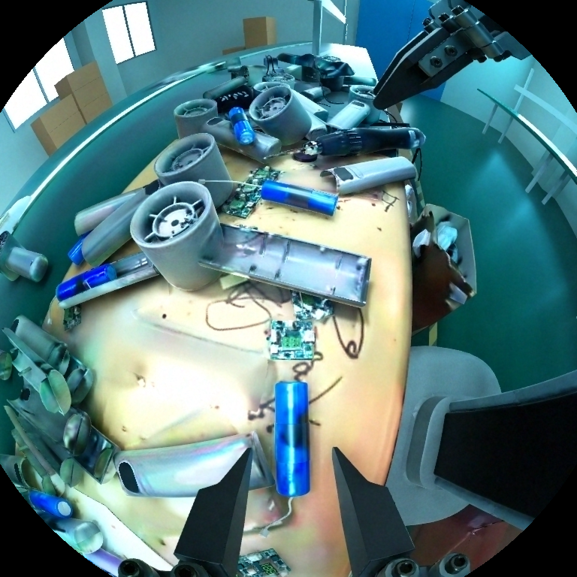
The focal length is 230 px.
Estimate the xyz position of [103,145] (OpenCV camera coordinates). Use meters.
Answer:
(-0.405, -0.313, 0.325)

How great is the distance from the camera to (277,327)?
0.469ft

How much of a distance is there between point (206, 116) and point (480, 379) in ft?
2.84

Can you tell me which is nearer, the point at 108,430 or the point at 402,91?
the point at 402,91

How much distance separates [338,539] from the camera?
80mm

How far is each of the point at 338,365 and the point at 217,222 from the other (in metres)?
0.12

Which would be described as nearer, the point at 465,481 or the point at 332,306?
the point at 332,306

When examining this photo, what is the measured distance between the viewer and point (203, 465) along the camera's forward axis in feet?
0.29

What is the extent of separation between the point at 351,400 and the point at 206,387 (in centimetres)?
8.8

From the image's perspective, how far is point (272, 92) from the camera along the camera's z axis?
0.20 meters

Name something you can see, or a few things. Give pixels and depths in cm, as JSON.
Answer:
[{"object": "small green circuit board", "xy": [300, 336], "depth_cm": 13.9}, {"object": "blue battery", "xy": [293, 481], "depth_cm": 8.8}, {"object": "open grey fan housing", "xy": [158, 226], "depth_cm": 13.2}]

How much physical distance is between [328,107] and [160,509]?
556mm

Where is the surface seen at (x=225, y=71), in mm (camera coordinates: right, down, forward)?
(-238, -813, 580)

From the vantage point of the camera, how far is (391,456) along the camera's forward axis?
10.6cm

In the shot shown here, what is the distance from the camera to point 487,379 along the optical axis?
19.21 inches

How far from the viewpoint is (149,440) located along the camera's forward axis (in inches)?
4.25

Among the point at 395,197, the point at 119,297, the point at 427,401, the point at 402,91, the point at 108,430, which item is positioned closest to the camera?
the point at 402,91

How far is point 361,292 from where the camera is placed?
0.14 meters
